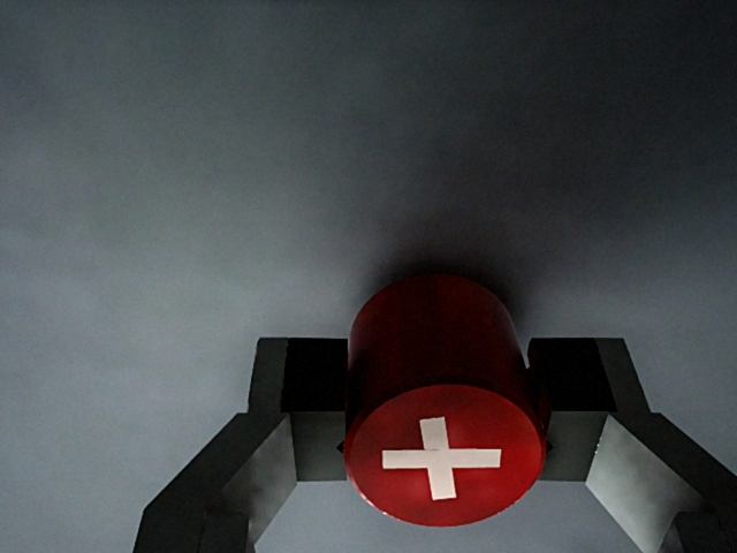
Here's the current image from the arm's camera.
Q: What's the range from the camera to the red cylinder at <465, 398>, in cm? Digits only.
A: 10.9
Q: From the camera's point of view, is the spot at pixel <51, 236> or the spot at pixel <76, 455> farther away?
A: spot at pixel <76, 455>
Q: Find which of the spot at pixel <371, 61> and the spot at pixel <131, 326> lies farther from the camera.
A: spot at pixel <131, 326>
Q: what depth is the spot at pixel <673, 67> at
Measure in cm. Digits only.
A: 12.2
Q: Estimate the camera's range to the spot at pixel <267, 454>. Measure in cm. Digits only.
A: 10.8
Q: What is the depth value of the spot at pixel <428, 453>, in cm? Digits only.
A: 11.4
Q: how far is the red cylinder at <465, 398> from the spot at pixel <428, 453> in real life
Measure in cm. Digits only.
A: 1.2
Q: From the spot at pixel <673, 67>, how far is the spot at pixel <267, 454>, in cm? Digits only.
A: 8.7
